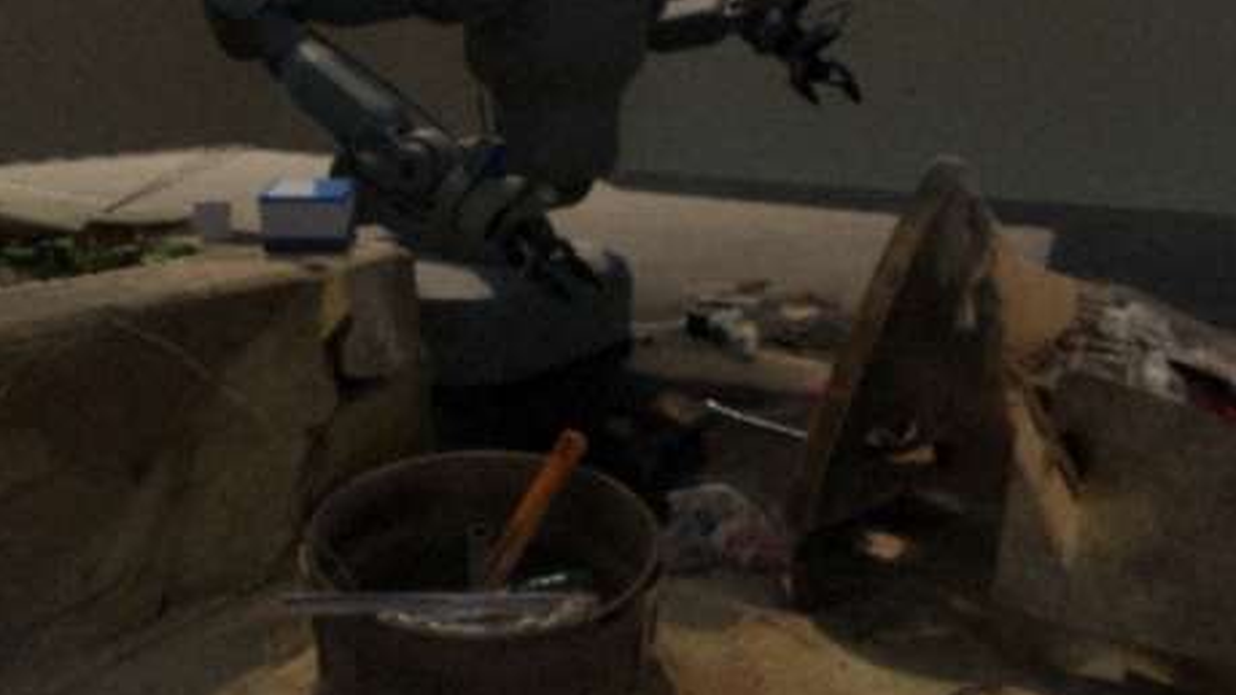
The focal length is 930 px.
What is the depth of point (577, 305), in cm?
170.1
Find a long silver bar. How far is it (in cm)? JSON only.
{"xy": [356, 602], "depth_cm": 80.2}
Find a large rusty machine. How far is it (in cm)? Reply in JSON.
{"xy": [1231, 443], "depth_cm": 90.7}
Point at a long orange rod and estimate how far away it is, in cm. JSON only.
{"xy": [494, 572], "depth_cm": 100.8}
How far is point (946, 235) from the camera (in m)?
1.03
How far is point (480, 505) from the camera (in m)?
1.12
